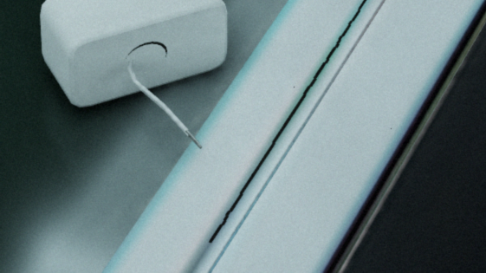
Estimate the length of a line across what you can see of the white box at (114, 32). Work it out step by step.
True size ≈ 4.4 cm
Endpoints: (40, 13), (223, 61)
Apparent size = √((223 - 40)² + (61 - 13)²) = 189 px
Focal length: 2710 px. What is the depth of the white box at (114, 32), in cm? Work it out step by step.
Distance = focal length × true size / apparent size = 2710 × 4.4 / 189 = 63.1 cm
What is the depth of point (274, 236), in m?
0.576
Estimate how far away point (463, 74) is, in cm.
62.3
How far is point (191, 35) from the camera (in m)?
0.609
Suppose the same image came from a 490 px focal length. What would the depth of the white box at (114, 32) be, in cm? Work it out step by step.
Distance = focal length × true size / apparent size = 490 × 4.4 / 189 = 11.4 cm
